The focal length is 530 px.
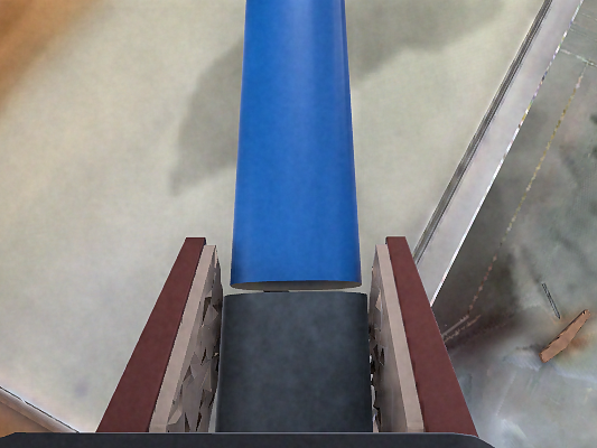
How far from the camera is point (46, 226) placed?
14.2 cm

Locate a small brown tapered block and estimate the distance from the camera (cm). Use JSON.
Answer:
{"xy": [548, 353], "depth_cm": 49.7}

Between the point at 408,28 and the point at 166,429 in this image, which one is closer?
the point at 166,429

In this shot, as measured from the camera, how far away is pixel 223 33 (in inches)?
6.05

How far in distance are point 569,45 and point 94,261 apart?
0.608 metres

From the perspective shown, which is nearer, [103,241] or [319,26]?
[319,26]

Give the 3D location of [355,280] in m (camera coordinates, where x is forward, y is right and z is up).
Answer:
(0.092, 0.010, -0.010)

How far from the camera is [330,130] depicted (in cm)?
9.5

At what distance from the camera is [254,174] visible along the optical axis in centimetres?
9.4

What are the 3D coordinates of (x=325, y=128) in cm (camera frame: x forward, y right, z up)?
(9.5, 0.5, 1.7)

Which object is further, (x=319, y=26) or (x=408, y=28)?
(x=408, y=28)

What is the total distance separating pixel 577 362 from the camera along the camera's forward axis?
50.2 cm

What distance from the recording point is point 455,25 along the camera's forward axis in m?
0.150

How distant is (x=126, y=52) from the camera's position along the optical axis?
154 mm

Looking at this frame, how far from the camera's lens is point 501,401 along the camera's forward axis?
49.7 cm

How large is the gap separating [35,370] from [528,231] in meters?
0.503

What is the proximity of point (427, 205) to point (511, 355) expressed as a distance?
1.405 ft
